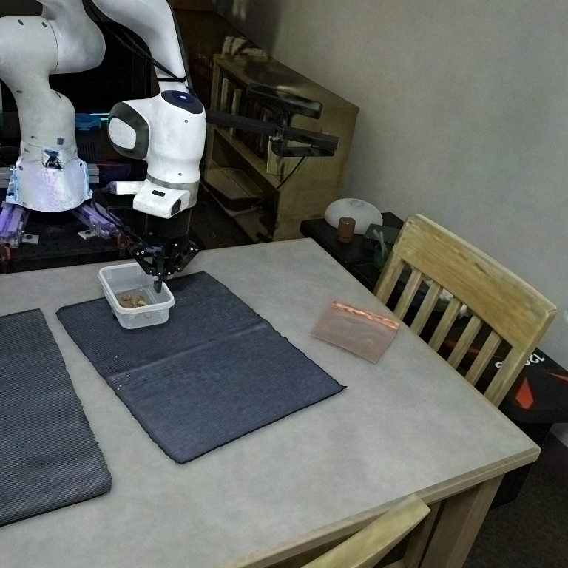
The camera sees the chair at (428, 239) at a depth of 1.4 metres.
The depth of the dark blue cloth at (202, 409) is 1.0 metres.
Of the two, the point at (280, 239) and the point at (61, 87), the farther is the point at (280, 239).
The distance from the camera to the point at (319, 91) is 2.8 metres.
